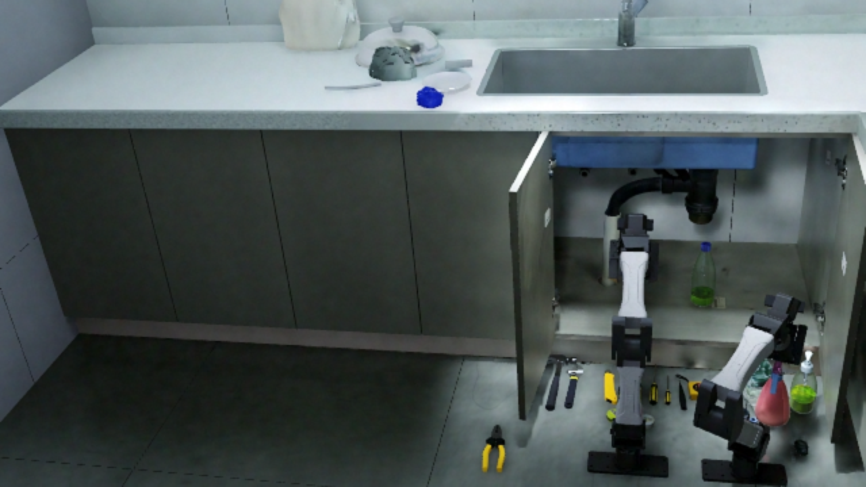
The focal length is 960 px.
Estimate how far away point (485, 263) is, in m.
2.672
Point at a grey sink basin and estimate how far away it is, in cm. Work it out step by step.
Position in the image: (510, 66)
Edge pixels: (485, 71), (763, 70)
Apparent span = √((763 - 485)² + (71 - 70)²) = 278 px
Physical span ≈ 74.5 cm
Depth = focal length · physical span / apparent span = 960 · 74.5 / 278 = 257.3 cm
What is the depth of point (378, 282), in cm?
277.7
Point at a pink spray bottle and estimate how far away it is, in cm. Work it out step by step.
Position in the image: (780, 406)
Edge pixels: (772, 372), (772, 426)
Apparent span = 426 - 372 = 54 px
Physical span ≈ 14.6 cm
Depth = focal length · physical span / apparent span = 960 · 14.6 / 54 = 259.6 cm
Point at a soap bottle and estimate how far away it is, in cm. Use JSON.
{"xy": [800, 397], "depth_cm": 252.9}
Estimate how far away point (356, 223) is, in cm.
269.2
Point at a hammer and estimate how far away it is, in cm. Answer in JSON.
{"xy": [552, 357], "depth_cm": 282.2}
